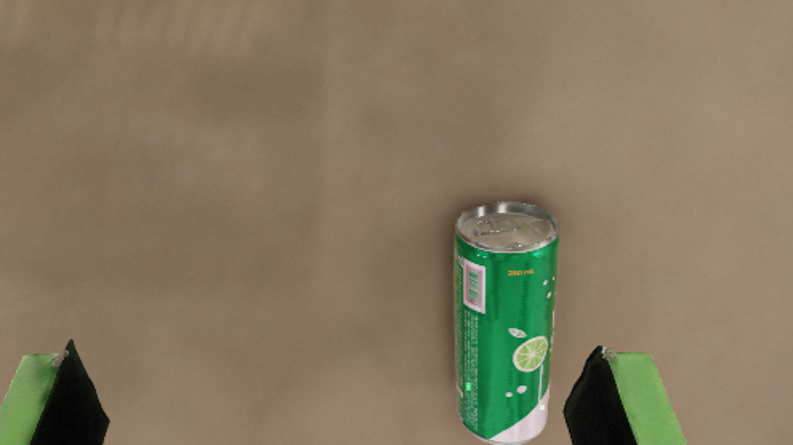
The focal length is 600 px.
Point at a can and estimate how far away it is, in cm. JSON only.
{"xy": [507, 268], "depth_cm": 28.7}
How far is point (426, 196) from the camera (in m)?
0.327
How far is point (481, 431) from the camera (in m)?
0.342
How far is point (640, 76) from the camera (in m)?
0.297
